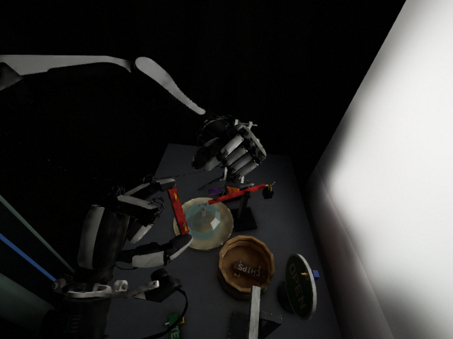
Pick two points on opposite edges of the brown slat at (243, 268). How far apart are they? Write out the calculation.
Actual span ≈ 8.5 cm
Edges: (233, 265), (264, 276)
Span in pixels = √((264 − 233)² + (276 − 265)²) = 33 px
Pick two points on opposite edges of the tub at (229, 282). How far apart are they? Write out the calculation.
Actual span ≈ 14.5 cm
Edges: (220, 251), (269, 284)
Span in pixels = √((269 − 220)² + (284 − 251)²) = 59 px
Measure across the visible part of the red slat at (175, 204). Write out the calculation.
Actual span ≈ 8.3 cm
Edges: (171, 188), (184, 233)
Span in pixels = √((184 − 171)² + (233 − 188)²) = 47 px
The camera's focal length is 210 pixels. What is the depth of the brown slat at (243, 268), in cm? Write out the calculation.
Depth = focal length × actual span ÷ span in pixels = 210 × 8.5 ÷ 33 = 54.1 cm
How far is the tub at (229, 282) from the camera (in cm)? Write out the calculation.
Depth = focal length × actual span ÷ span in pixels = 210 × 14.5 ÷ 59 = 51.6 cm
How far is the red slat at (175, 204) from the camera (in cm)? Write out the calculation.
Depth = focal length × actual span ÷ span in pixels = 210 × 8.3 ÷ 47 = 37.1 cm
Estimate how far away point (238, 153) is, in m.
0.408
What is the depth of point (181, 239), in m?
0.363
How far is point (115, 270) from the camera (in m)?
0.565
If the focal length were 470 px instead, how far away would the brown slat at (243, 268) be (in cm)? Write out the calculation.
Depth = focal length × actual span ÷ span in pixels = 470 × 8.5 ÷ 33 = 121.1 cm
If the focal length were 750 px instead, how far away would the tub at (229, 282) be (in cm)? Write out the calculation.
Depth = focal length × actual span ÷ span in pixels = 750 × 14.5 ÷ 59 = 184.3 cm
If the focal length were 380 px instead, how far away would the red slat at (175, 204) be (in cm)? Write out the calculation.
Depth = focal length × actual span ÷ span in pixels = 380 × 8.3 ÷ 47 = 67.1 cm
